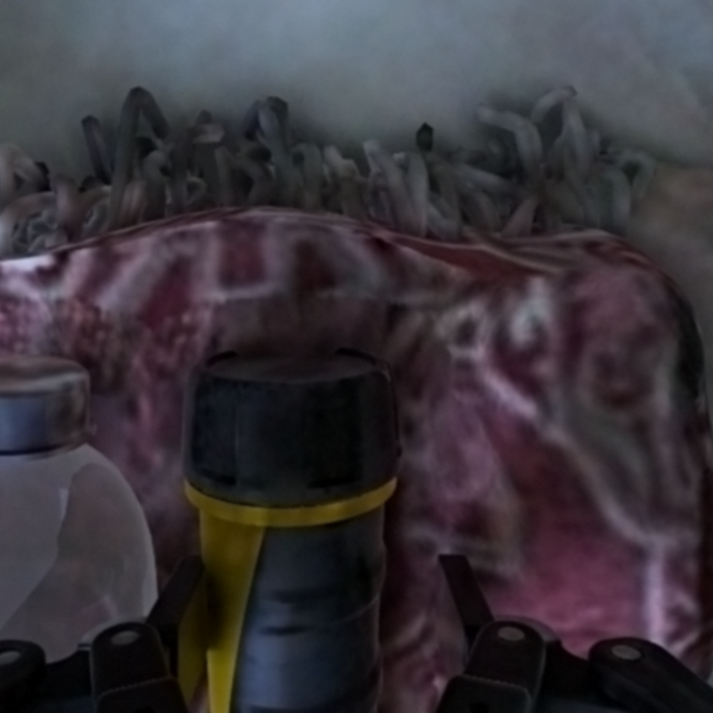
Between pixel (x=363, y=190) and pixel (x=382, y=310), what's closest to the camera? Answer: pixel (x=382, y=310)
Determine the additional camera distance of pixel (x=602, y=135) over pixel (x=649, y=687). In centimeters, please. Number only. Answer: 10.8
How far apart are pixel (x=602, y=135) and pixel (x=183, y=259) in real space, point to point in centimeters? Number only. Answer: 13.9
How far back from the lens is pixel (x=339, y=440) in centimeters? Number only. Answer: 14.0
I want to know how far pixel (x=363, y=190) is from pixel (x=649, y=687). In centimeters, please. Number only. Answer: 14.6
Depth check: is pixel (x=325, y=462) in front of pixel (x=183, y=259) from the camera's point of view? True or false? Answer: True.
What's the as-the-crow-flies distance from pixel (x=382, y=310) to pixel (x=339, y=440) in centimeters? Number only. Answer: 4.5
